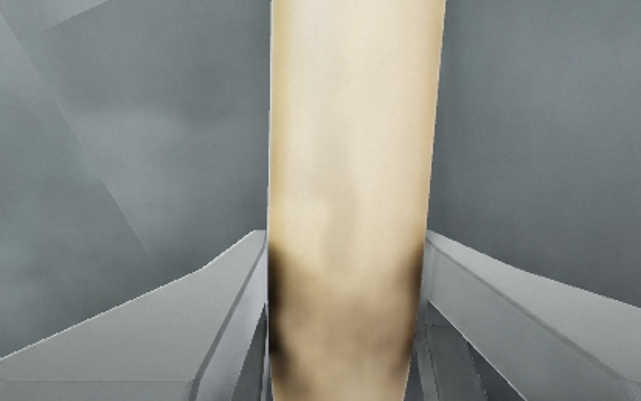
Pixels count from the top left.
Operator: the depth at the spot at pixel (421, 72)? [metres] No need to be exact.
Robot: I'd estimate 0.11 m.
Operator: the depth at the spot at pixel (565, 317)? [metres] No need to be exact.
Robot: I'd estimate 0.07 m.
Operator: the depth at the spot at pixel (557, 73)? [metres] No need to be exact.
Robot: I'd estimate 0.15 m.
Operator: the depth at the spot at pixel (121, 131)? [metres] No need to be exact.
Robot: I'd estimate 0.15 m.
Operator: the depth at the spot at pixel (573, 230)? [metres] No need to be exact.
Robot: I'd estimate 0.16 m.
